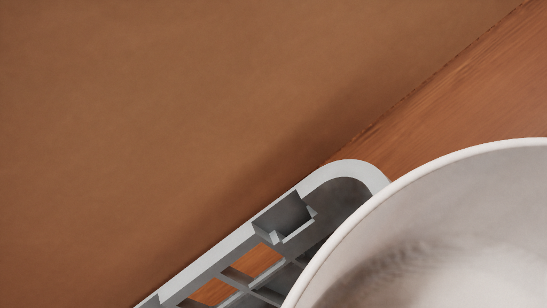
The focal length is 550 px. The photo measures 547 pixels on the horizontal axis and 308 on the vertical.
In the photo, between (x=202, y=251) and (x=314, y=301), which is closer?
(x=314, y=301)

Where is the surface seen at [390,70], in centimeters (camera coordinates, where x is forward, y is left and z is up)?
(37.8, -8.0, 5.7)

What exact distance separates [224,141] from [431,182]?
27.3 centimetres

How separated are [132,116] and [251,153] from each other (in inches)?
3.53

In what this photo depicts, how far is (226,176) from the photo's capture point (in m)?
0.39

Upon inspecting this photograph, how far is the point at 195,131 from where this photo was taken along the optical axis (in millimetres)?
349

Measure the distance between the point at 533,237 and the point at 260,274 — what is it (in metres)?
0.22

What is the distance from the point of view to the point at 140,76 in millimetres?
310

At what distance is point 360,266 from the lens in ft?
0.41

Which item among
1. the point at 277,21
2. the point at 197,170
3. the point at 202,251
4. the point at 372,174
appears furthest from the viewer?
the point at 202,251

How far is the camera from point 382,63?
1.220 ft

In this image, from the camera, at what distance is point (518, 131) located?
0.34 meters

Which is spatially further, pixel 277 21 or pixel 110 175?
pixel 110 175

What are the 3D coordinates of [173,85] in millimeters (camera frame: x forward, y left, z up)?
(321, 58, 40)

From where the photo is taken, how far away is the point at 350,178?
268 mm

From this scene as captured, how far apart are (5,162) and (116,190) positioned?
69mm

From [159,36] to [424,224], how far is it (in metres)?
0.22

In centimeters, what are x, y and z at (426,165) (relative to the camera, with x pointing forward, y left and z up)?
(9.1, -2.5, -0.2)

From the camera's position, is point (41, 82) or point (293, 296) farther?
point (41, 82)

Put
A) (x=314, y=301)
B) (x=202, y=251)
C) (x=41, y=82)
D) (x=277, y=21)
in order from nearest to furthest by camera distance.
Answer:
1. (x=314, y=301)
2. (x=41, y=82)
3. (x=277, y=21)
4. (x=202, y=251)

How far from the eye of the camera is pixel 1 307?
39.1 cm

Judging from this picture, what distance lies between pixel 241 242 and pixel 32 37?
0.15m

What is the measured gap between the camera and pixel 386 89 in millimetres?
388
